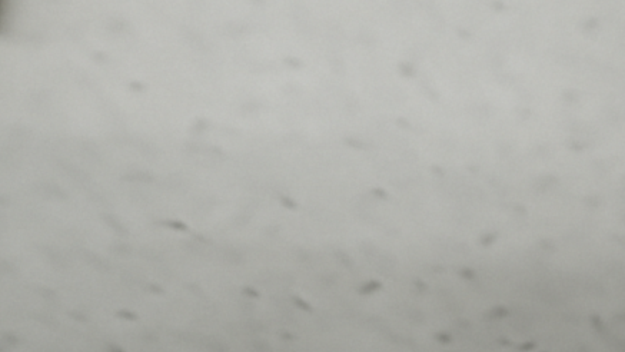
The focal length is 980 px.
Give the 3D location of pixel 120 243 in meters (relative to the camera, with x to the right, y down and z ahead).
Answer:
(-0.032, 0.011, 0.165)

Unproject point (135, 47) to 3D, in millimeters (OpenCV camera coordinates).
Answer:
(-28, -20, 157)

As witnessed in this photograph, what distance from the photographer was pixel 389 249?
163 mm

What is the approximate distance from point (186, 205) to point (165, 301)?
18mm

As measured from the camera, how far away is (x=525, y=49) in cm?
15.4

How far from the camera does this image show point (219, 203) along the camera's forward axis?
0.163 m

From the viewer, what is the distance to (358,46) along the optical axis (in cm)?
15.5

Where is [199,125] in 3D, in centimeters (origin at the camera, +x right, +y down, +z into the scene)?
(-1.8, -0.8, 16.0)

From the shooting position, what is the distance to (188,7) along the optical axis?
0.155 meters

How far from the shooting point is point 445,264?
0.164 m

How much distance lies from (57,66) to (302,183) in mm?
43

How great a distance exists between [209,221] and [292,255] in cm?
1.5

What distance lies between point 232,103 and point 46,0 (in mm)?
33

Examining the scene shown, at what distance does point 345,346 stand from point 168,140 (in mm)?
46

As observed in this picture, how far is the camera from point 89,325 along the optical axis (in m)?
0.170

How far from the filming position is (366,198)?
6.35 inches

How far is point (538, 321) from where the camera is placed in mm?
165

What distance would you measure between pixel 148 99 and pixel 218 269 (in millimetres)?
31
